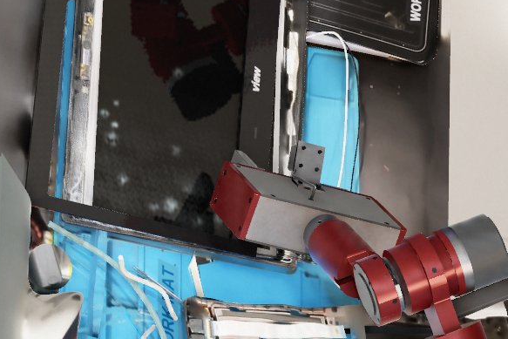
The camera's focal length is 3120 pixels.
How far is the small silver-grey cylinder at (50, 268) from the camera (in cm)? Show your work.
Real size ≈ 4.2 cm
Edge pixels: (50, 244), (50, 291)
Size in the image = 291 − 244 = 47 px
Depth = focal length × real size ÷ size in the image = 3120 × 4.2 ÷ 47 = 278.8 cm
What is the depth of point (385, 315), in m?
2.55
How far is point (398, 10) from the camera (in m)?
3.01
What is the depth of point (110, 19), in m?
2.87
